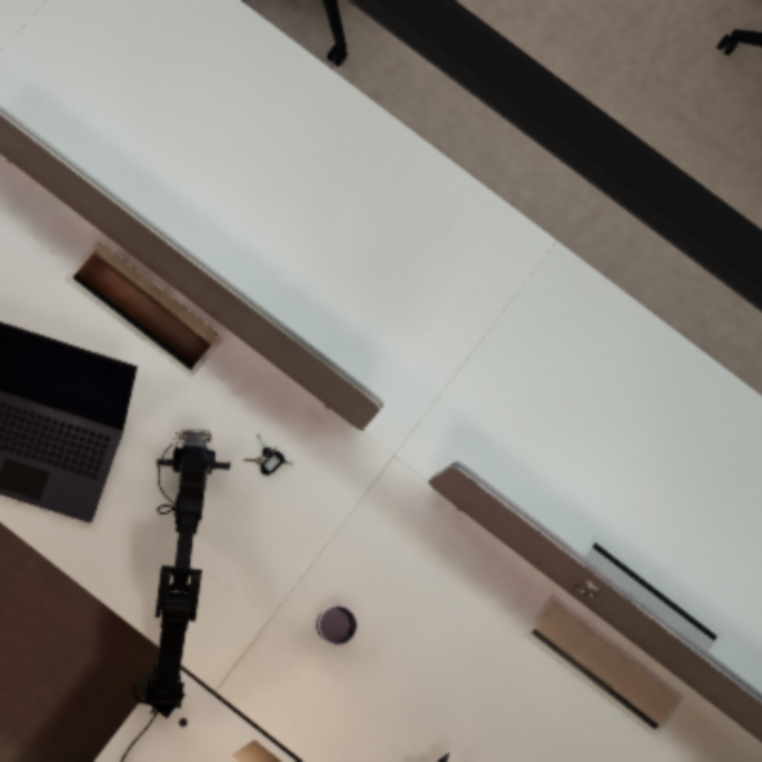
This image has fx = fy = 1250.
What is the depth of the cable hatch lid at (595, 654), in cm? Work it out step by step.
Real size ~ 36.6 cm
Endpoints: (544, 615), (666, 710)
Size in the image = sqrt((666 - 544)**2 + (710 - 615)**2) = 155 px
Distance = focal length * real size / size in the image = 1250 * 36.6 / 155 = 295.2 cm
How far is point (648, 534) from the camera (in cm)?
306.7
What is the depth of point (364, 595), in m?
2.973
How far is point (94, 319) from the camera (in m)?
3.042
